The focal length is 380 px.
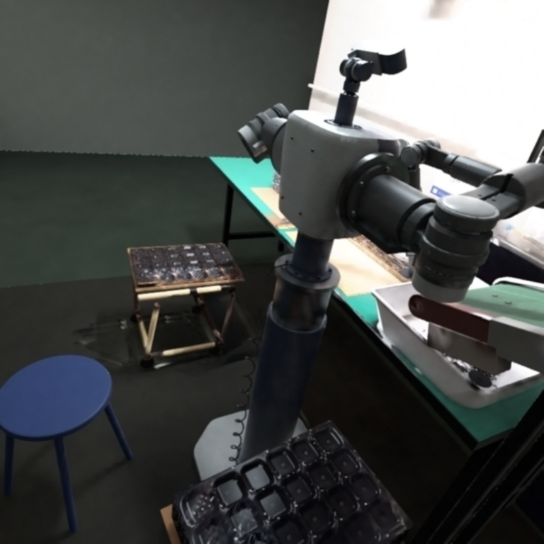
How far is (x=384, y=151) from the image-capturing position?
0.788m

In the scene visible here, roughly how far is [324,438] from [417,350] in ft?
1.168

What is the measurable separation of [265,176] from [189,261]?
0.822 m

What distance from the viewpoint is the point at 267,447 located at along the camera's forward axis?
1.350m

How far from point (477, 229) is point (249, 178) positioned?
1849 mm

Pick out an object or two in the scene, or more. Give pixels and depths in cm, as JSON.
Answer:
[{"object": "plastic-wrapped tray", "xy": [202, 265], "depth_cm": 185.8}]

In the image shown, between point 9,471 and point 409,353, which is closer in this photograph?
point 409,353

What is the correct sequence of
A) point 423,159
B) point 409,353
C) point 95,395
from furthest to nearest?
point 95,395 > point 409,353 > point 423,159

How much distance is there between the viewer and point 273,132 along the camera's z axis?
108.4cm

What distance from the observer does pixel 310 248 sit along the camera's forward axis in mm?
988

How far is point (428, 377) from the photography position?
105.7 centimetres

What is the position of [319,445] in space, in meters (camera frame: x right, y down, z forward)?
(0.128, 0.473, 1.046)

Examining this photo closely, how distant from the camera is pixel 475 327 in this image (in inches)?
34.29

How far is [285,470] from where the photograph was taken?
0.975m

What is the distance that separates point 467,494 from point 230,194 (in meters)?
2.159

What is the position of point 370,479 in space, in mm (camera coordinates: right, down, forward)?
(252, 533, 988)

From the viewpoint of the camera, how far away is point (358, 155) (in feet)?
2.521

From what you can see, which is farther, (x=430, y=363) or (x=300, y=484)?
(x=430, y=363)
